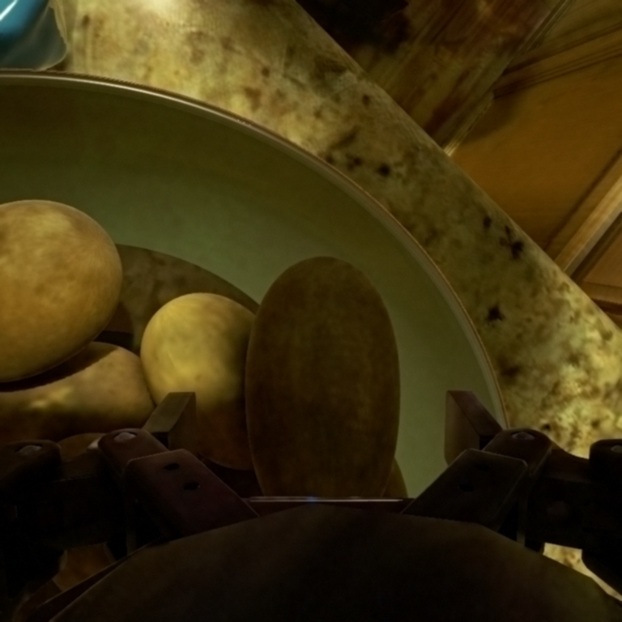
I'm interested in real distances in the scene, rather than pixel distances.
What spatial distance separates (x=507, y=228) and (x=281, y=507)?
0.238 meters

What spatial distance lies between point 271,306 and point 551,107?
81.5cm

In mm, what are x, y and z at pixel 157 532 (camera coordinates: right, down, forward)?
(-28, 40, 109)

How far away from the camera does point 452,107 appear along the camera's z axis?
124.3 centimetres

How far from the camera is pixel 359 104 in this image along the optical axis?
276mm

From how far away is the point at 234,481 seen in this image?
23.6 cm

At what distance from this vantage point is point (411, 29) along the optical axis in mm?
1197

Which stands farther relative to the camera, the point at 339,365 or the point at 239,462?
the point at 239,462

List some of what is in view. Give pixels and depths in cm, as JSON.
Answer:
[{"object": "large potato", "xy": [327, 406], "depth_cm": 17.1}]

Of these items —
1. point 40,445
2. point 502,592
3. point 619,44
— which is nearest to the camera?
point 502,592

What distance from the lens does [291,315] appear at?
0.587ft

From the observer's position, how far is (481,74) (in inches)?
49.11

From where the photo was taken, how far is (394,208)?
28.7 centimetres

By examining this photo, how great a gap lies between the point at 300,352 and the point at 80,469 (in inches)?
2.72

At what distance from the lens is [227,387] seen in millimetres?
208

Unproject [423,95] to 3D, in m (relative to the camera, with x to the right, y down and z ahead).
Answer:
(0.229, -0.440, 1.224)

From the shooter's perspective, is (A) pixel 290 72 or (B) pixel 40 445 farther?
(A) pixel 290 72

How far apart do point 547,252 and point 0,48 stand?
54.5cm
